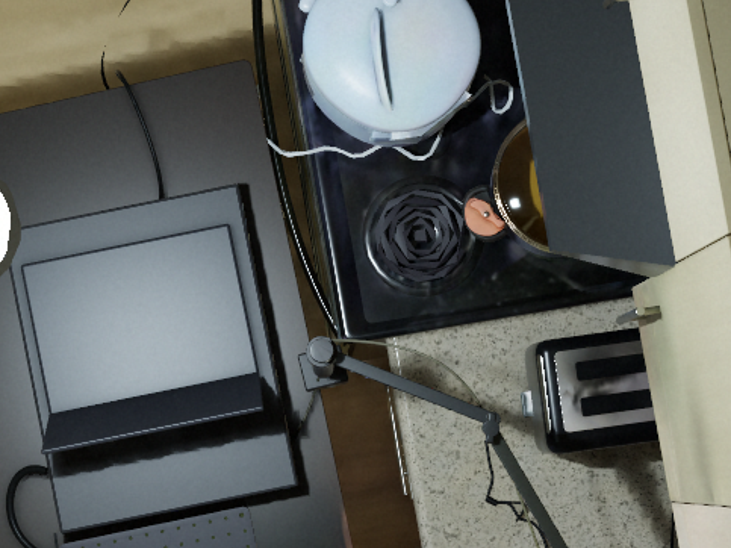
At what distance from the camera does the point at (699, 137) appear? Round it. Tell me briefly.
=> Roughly 2.8 m.
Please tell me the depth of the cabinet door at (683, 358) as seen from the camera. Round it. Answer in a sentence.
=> It's 3.2 m away.
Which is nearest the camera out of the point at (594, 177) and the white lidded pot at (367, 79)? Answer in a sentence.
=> The point at (594, 177) is closest.
